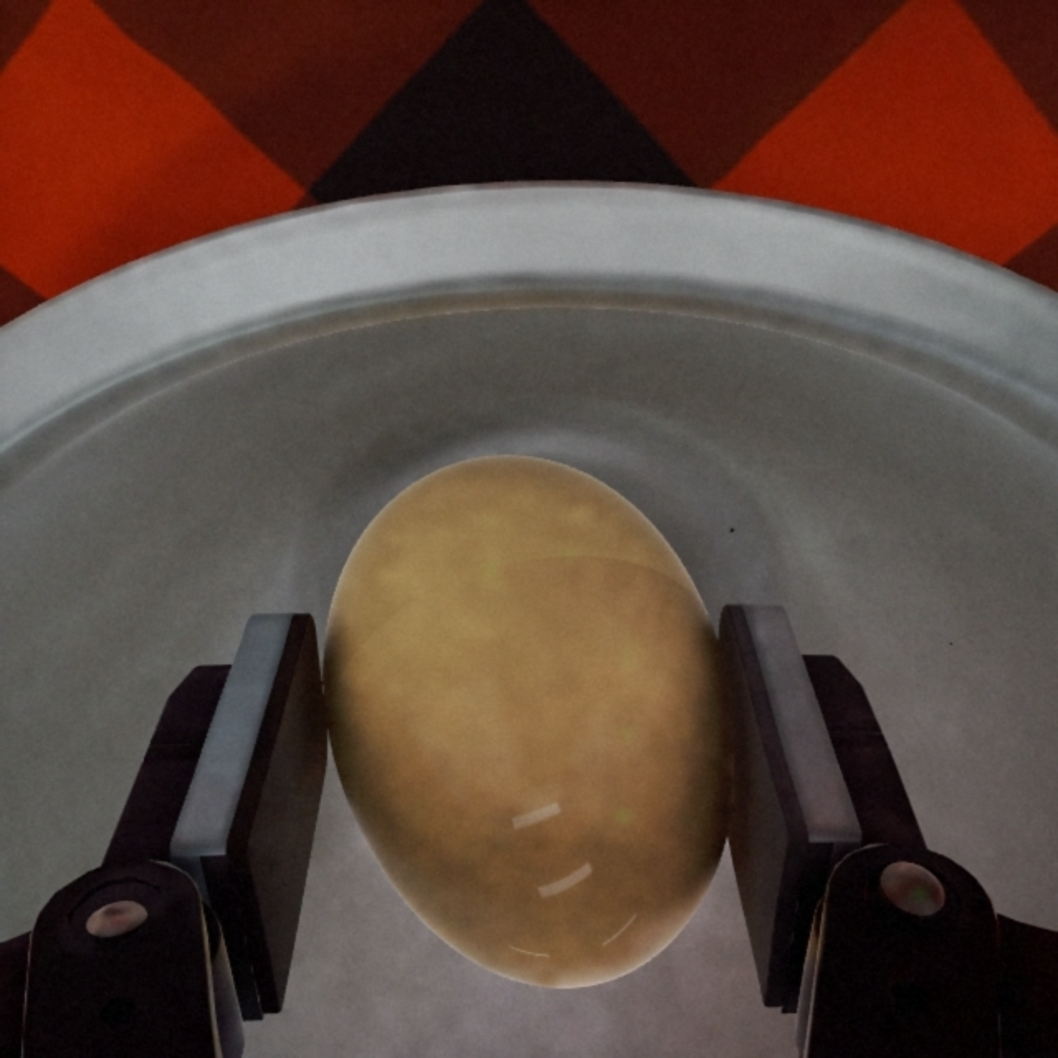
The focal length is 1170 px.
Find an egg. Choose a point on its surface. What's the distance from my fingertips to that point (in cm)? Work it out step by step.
Where the fingertips would meet: pixel (517, 663), depth ≈ 13.6 cm
Egg: pixel (571, 795), depth ≈ 10.5 cm
Ahead = object depth - fingertip depth = 10.5 - 13.6 = -3.1 cm
Right of the fingertips ≈ 0.5 cm
Down from the fingertips ≈ 0.8 cm
Distance = sqrt(ahead^2 + right^2 + down^2) = sqrt((-3.1)^2 + 0.5^2 + 0.8^2) = 3.2 cm
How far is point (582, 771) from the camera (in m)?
0.106
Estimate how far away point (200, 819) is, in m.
0.099
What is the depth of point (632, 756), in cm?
10.7
